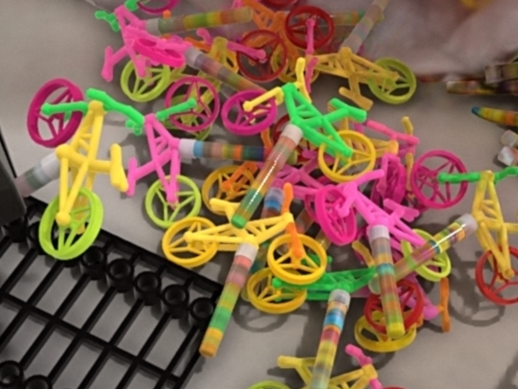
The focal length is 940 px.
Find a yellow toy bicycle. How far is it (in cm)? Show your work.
Location: (62, 159)
Endpoints: (52, 256), (92, 89)
Size in pixels = sqrt((92 - 52)^2 + (256 - 89)^2) = 172 px
Physical size ≈ 6.3 cm
Depth = focal length * physical size / size in pixels = 940 * 6.3 / 172 = 34.4 cm
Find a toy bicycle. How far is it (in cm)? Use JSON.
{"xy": [238, 50], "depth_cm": 50.4}
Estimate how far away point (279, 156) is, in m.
0.46
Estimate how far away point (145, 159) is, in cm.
49.3
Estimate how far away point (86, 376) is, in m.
0.42
